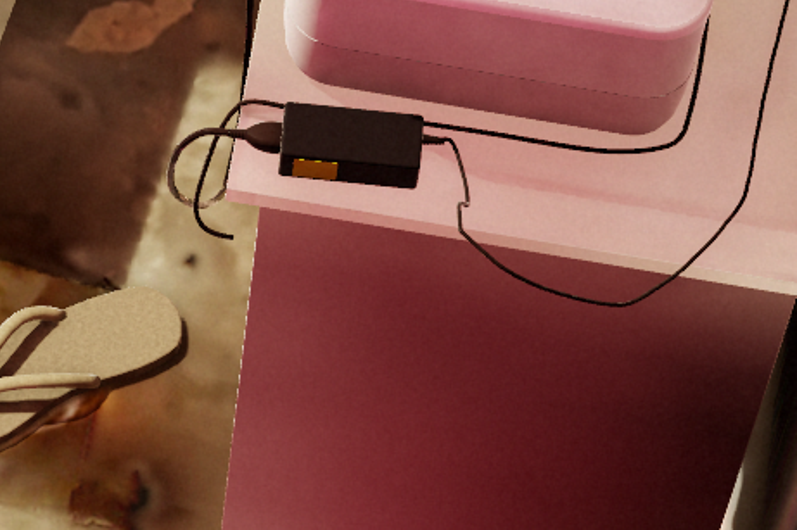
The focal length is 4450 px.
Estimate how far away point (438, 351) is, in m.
3.20
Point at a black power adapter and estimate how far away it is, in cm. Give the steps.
Location: (365, 137)
Edges: (228, 132), (421, 152)
Apparent size = √((421 − 228)² + (152 − 132)²) = 194 px
Physical size ≈ 13.3 cm
Distance from the camera = focal length × physical size / apparent size = 4450 × 13.3 / 194 = 305.1 cm
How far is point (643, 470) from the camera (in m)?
3.30
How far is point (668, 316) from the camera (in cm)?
310.8
